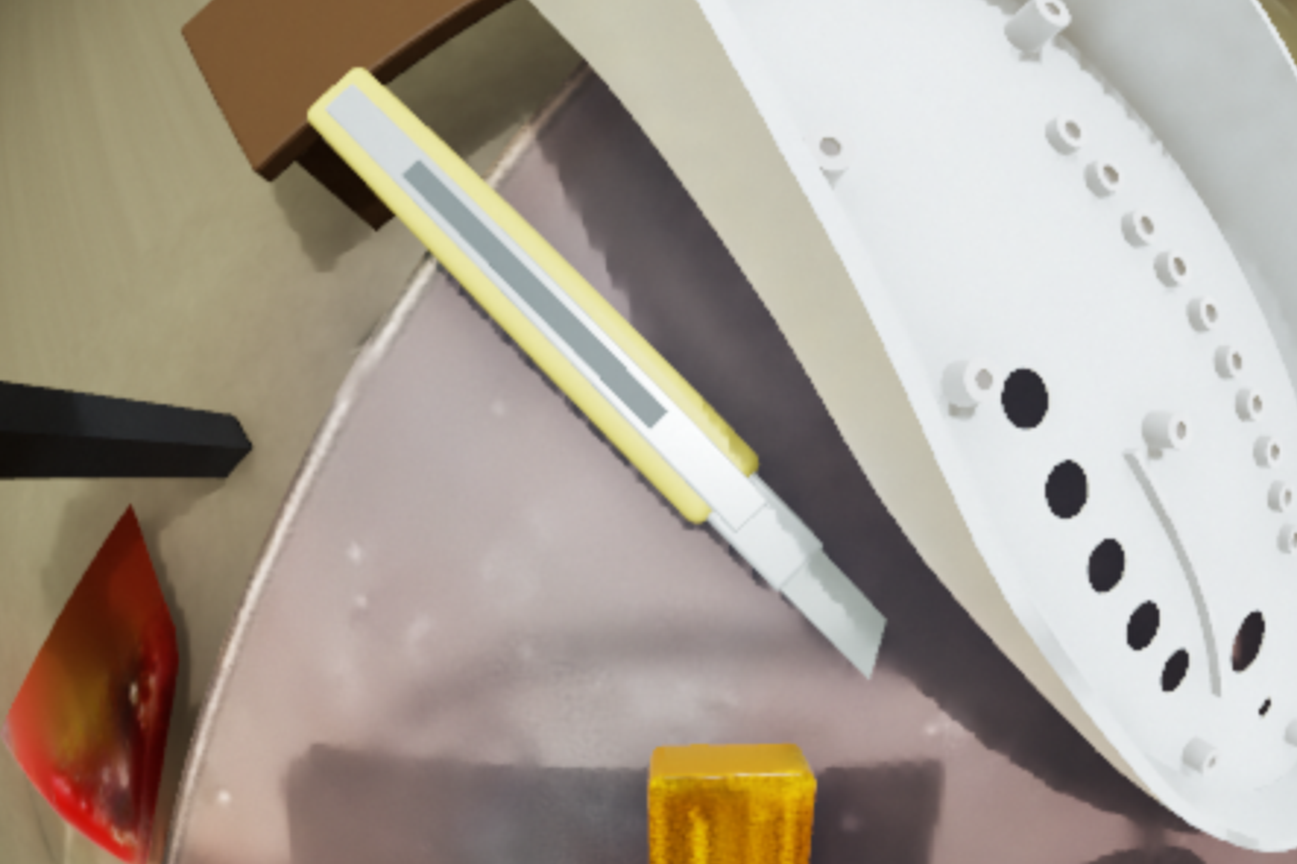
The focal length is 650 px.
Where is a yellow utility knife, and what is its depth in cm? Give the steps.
Position in the image: (695, 461)
Endpoints: (577, 405), (645, 340)
Size in the image = √((645 − 577)² + (405 − 340)²) = 94 px
Real size ≈ 1.3 cm
Depth = focal length × real size ÷ size in the image = 650 × 1.3 ÷ 94 = 9.0 cm
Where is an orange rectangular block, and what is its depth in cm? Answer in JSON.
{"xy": [709, 795], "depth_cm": 8.6}
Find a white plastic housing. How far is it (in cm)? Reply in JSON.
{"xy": [1020, 106], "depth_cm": 7.4}
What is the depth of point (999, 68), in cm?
7.2
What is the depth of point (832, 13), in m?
0.072
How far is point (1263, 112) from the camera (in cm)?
6.1
